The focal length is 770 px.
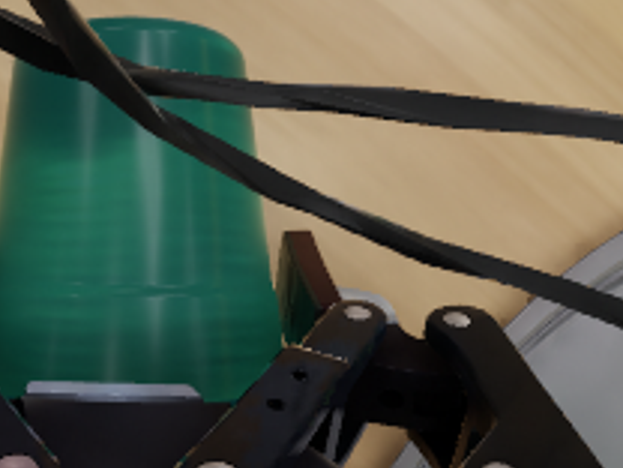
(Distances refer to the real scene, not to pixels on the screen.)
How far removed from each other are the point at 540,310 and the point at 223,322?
0.15 meters

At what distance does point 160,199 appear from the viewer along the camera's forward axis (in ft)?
0.49

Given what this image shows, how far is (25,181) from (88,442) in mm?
67

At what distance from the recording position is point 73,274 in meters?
0.14

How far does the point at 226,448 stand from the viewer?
0.10 meters

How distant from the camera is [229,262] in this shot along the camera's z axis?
0.16m

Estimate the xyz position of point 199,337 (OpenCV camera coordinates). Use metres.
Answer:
(-0.021, 0.020, 0.147)

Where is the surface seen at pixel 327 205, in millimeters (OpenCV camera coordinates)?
(2, -3, 77)

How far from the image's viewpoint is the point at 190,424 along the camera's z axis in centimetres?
11.6

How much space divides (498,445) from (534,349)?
0.567 ft

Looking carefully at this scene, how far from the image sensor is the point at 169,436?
11.2 centimetres

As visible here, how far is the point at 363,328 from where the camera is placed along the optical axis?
0.463ft

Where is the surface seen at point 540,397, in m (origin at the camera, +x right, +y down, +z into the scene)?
(0.038, 0.027, 0.123)

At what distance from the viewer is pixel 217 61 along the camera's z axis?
16.3 centimetres

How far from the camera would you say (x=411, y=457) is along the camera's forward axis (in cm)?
25.7

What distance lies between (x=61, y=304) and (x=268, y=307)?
0.148 ft
